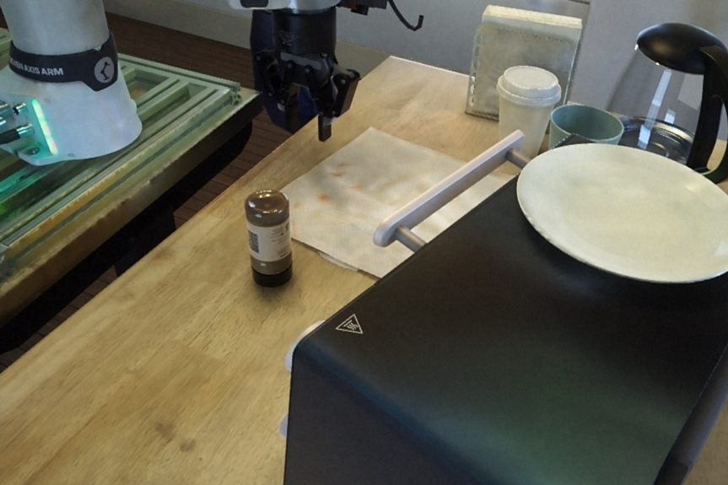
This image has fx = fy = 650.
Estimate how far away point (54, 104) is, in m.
0.821
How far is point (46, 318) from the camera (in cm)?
83.7
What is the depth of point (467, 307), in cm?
41.9
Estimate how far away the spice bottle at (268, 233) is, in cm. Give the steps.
Actual size ≈ 9.0 cm
Opposite edges: (266, 189), (271, 273)
Size in pixels = √((271 - 266)² + (273 - 189)²) = 84 px
Depth = focal length × actual size / size in pixels = 650 × 9.0 / 84 = 69.6 cm
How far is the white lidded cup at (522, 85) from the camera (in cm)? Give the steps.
Actual size ≈ 8.9 cm
Opposite edges: (497, 82), (560, 90)
Size in pixels = √((560 - 497)² + (90 - 82)²) = 64 px
Depth = focal length × actual size / size in pixels = 650 × 8.9 / 64 = 90.4 cm
